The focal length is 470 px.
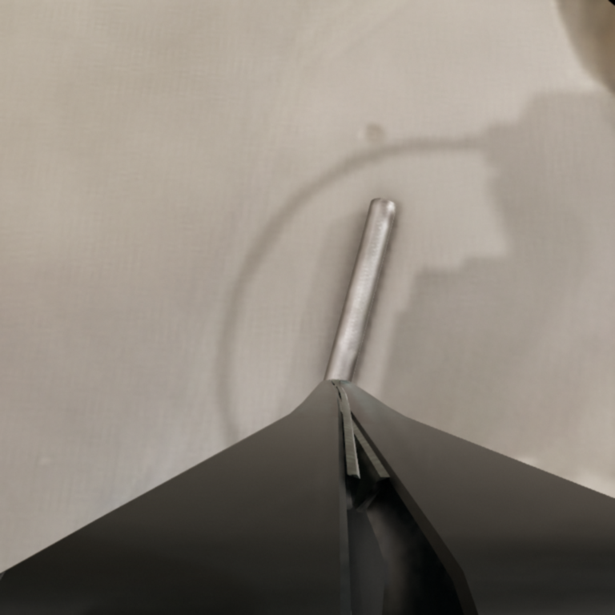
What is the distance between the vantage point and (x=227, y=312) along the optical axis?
19.2cm

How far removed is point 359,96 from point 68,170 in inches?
5.12

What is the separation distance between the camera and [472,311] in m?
0.192

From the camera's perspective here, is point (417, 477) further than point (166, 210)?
No

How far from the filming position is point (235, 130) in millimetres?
205

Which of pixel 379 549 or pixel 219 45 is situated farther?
pixel 219 45

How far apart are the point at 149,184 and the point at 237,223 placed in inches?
1.64

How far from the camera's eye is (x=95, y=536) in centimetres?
3.1

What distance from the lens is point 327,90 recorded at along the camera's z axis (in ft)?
0.683

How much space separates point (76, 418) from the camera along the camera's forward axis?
18.5cm

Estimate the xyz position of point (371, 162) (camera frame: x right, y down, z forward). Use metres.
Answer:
(0.028, -0.062, 0.203)

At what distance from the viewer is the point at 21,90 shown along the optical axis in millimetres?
208

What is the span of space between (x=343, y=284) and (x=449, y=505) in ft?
0.523

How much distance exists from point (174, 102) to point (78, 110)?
0.042 m

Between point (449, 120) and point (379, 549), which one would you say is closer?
point (379, 549)

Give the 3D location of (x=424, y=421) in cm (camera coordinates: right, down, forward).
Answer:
(4.6, 4.5, 18.5)

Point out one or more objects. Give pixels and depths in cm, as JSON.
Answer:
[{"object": "slender metal rod", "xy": [344, 339], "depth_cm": 18.0}]

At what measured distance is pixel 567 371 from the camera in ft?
0.618
